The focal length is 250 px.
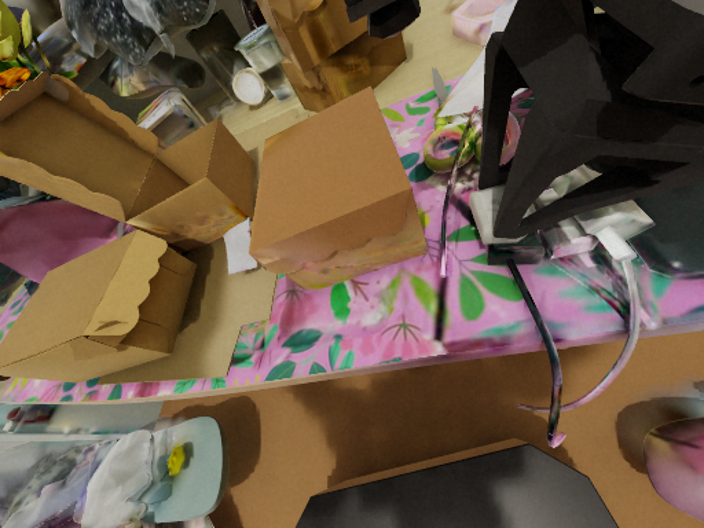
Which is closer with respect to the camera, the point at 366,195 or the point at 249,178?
the point at 366,195

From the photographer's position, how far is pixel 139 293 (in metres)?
0.218

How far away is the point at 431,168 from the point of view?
9.30 inches

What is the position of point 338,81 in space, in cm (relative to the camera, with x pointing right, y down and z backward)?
(-1.7, -24.0, -33.1)

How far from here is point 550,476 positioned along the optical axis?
0.450m

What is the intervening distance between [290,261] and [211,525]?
1.025 metres

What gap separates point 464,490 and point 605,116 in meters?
0.646

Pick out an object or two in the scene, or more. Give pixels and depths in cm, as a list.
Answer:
- flat brown cardboard sheet [213, 345]: 23.2 cm
- open brown box [113, 158]: 30.4 cm

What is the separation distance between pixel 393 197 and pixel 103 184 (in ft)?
1.085

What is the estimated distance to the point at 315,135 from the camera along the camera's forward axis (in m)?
0.213

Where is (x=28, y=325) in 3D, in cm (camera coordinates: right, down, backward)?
(-30.4, 5.7, -23.6)

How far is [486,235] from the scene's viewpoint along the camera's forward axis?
154 mm

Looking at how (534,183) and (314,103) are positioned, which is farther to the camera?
(314,103)

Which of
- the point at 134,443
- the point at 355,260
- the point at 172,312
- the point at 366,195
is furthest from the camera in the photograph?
the point at 134,443

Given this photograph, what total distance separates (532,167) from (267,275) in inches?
8.89

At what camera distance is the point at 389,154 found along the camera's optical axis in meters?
0.164

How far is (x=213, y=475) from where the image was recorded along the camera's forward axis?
0.711 meters

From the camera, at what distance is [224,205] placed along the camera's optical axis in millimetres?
285
